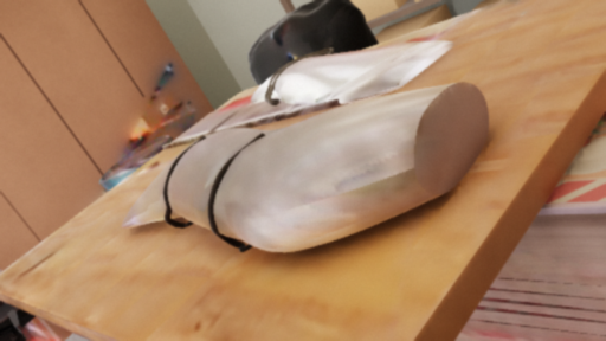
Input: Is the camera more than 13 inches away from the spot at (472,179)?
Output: No
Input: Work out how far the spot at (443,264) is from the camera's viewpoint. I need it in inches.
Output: 7.4
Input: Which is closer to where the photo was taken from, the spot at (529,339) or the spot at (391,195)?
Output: spot at (391,195)
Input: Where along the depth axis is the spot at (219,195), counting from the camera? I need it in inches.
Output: 10.5
